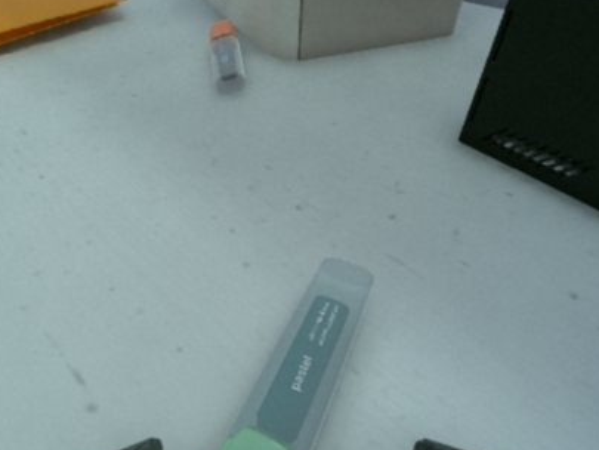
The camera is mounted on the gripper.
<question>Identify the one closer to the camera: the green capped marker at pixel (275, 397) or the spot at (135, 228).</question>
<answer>The green capped marker at pixel (275, 397)</answer>
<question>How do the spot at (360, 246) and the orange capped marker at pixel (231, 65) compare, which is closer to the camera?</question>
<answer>The spot at (360, 246)</answer>
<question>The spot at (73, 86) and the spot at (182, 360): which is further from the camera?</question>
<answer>The spot at (73, 86)</answer>
